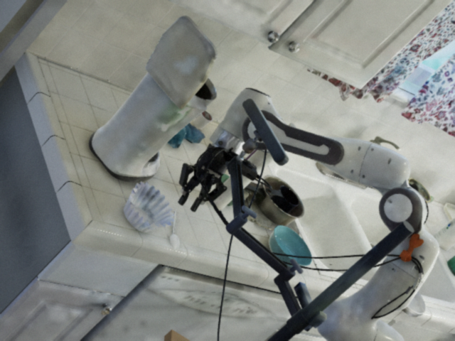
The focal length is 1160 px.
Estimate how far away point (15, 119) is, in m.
3.11
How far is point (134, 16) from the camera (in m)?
3.18
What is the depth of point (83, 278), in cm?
293.4
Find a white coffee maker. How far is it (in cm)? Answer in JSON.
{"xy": [188, 82], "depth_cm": 276.6}
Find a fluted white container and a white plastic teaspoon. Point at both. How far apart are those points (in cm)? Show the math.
Fluted white container: at (148, 213), depth: about 299.2 cm
White plastic teaspoon: at (175, 244), depth: about 298.2 cm
Gap in the image plane: about 10.5 cm
Depth gap = 299.2 - 298.2 = 1.0 cm
Straight-line distance = sqrt(gap in the image plane^2 + depth gap^2) = sqrt(10.5^2 + 1.0^2) = 10.5 cm
